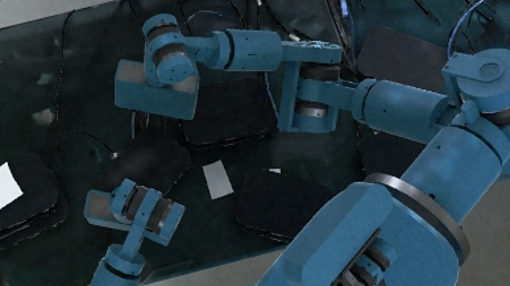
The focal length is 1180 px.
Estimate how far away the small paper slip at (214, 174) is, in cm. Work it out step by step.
Actual size ≈ 6.6 cm
Edge pixels: (211, 163), (222, 196)
Size in pixels = sqrt((222 - 211)^2 + (196 - 163)^2) = 35 px
Depth = focal length * actual size / size in pixels = 1180 * 6.6 / 35 = 222.5 cm
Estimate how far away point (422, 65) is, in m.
2.220
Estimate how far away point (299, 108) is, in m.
2.008
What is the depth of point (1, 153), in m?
2.210
